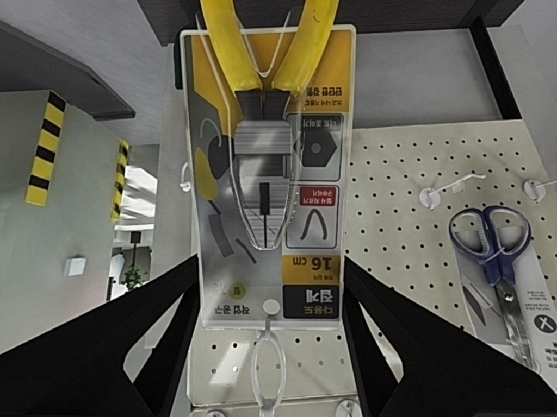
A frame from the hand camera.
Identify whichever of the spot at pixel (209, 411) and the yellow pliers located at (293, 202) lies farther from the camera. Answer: The spot at pixel (209, 411).
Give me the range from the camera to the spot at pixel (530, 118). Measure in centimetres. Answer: 42.6 centimetres.
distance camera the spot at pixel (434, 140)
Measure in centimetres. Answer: 37.7 centimetres.
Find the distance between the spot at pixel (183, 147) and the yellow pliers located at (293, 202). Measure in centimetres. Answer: 38.3 centimetres.
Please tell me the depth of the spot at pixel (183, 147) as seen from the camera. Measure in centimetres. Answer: 40.9 centimetres.
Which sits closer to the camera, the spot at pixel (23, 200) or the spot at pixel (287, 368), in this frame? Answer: The spot at pixel (287, 368).
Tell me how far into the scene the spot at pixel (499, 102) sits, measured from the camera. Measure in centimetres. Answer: 42.5 centimetres.
